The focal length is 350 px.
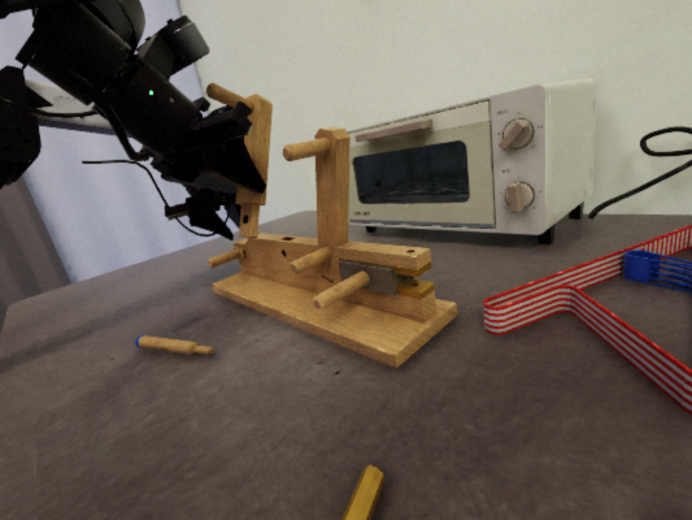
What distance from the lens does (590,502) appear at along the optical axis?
0.17 metres

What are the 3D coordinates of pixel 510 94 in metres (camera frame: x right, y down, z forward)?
(0.193, -0.195, 0.418)

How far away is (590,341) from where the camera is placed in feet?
0.92

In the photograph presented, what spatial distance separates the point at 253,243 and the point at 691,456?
453 mm

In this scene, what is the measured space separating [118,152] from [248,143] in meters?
1.32

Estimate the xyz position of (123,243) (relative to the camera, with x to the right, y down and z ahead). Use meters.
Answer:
(-0.938, -0.069, 1.407)

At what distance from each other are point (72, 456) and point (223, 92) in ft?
1.09

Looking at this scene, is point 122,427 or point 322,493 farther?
point 122,427

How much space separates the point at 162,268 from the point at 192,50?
1.881 ft

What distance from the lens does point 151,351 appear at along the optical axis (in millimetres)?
387

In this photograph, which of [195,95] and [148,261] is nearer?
[148,261]

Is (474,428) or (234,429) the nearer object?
(474,428)

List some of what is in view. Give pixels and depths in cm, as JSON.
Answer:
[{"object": "white toaster oven", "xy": [512, 152], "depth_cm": 43.9}, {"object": "heddle peg", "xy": [194, 350], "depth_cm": 35.5}, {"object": "pin", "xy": [365, 495], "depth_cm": 17.6}, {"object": "loom", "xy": [405, 313], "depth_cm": 32.7}, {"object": "warp", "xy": [627, 261], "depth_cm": 35.4}]

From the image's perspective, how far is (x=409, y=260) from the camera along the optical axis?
301 millimetres

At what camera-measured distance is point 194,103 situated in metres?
0.30

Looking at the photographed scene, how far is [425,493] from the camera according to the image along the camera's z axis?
185 millimetres

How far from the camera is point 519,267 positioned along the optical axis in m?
0.43

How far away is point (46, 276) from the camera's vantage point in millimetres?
1229
